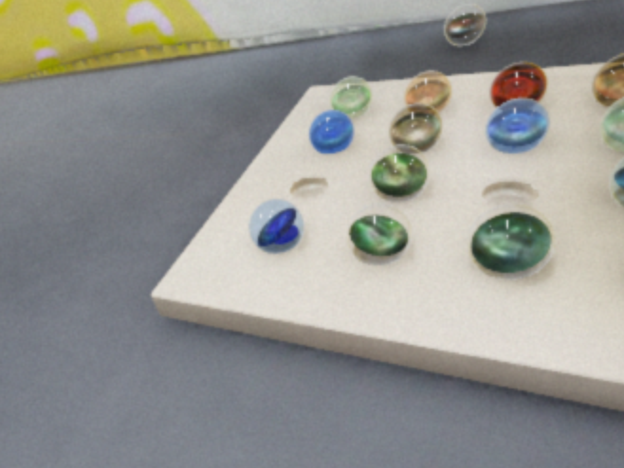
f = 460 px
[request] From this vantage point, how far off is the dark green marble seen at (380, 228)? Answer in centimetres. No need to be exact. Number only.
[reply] 10
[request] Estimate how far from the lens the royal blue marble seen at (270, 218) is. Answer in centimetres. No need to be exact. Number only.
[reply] 11
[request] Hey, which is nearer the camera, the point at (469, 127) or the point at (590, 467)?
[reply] point at (590, 467)
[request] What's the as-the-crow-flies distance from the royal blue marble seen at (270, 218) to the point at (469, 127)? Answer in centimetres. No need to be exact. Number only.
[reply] 7
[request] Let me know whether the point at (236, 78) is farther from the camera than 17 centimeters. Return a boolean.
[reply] True
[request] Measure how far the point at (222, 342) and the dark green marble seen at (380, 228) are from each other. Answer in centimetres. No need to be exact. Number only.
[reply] 4
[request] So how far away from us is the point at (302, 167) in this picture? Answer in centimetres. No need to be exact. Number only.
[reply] 14
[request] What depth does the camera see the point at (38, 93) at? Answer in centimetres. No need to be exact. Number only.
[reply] 30
